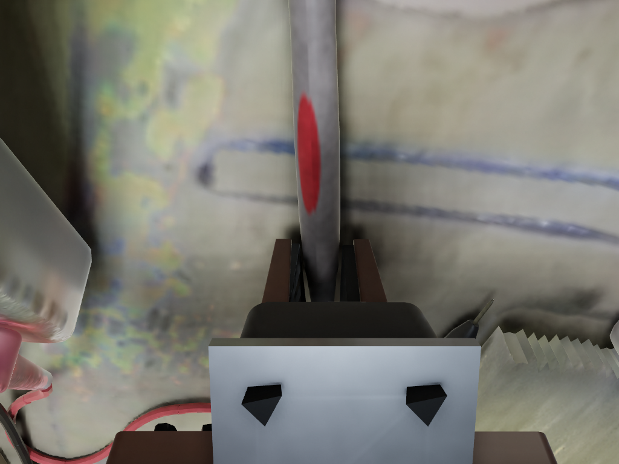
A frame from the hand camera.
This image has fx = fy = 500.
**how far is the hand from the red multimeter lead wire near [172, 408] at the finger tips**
About 8.9cm straight-line.

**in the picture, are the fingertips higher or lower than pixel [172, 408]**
In the picture, the fingertips appear higher than pixel [172, 408].

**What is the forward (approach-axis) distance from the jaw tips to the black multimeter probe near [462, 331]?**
Roughly 0.6cm.

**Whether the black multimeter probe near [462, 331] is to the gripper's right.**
yes

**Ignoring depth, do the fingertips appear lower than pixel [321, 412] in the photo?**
No.

